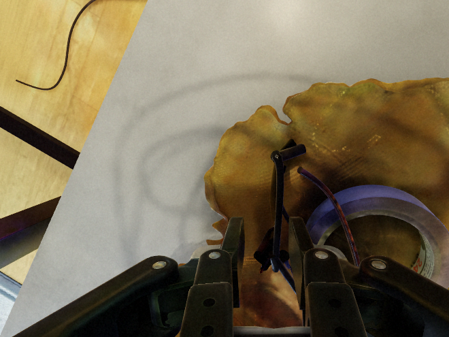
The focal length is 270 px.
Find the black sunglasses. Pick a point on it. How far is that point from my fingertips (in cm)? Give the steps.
Where the fingertips would meet: pixel (266, 233), depth ~ 14.4 cm
Black sunglasses: pixel (267, 258), depth ~ 15.8 cm
Ahead = object depth - fingertip depth = 15.8 - 14.4 = 1.4 cm
Right of the fingertips ~ 0.1 cm
Down from the fingertips ~ 1.8 cm
Distance = sqrt(ahead**2 + right**2 + down**2) = sqrt(1.4**2 + 0.1**2 + 1.8**2) = 2.3 cm
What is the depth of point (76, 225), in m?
0.262
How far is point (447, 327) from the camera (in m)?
0.068
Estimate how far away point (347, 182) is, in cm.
18.8
